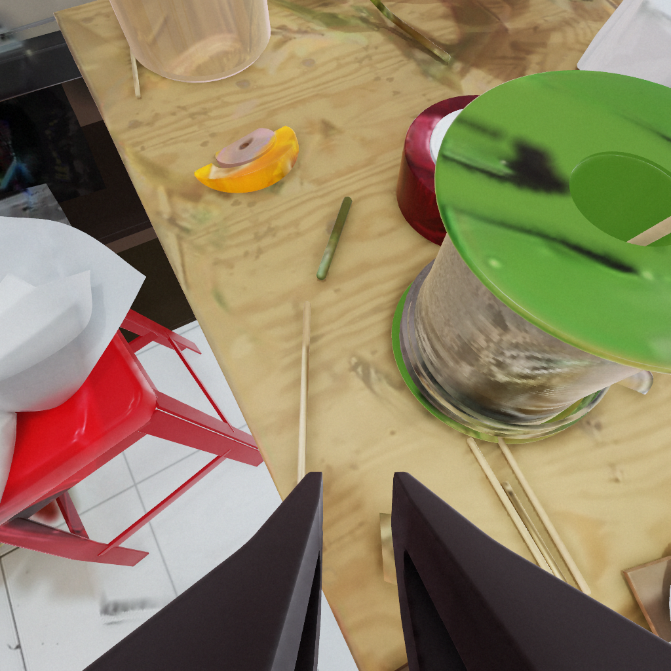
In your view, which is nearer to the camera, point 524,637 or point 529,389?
point 524,637

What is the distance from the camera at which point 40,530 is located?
0.553 metres

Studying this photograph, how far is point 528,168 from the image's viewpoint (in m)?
0.109

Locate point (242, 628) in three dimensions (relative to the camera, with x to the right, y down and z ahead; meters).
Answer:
(-0.008, 0.024, 0.033)

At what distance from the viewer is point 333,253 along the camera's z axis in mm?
215

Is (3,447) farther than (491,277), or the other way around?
(3,447)

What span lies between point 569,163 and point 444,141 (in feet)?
0.114

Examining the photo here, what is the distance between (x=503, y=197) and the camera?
0.105m

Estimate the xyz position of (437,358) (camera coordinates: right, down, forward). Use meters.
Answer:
(0.042, 0.010, 0.165)

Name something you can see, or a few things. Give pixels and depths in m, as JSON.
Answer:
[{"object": "green stem offcut", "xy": [325, 256], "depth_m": 0.212}, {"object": "skewer", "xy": [523, 533], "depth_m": 0.163}, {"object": "red plastic stool", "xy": [92, 430], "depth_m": 0.484}]

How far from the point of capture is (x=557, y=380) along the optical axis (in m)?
0.127

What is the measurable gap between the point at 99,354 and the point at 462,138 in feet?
1.618

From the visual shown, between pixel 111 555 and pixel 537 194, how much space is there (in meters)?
0.911

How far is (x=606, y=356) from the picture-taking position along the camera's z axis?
8.9 cm

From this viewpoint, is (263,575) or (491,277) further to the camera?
(491,277)

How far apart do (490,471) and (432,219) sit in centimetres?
12.5

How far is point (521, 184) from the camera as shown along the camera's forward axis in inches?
4.21

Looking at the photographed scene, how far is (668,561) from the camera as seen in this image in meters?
0.158
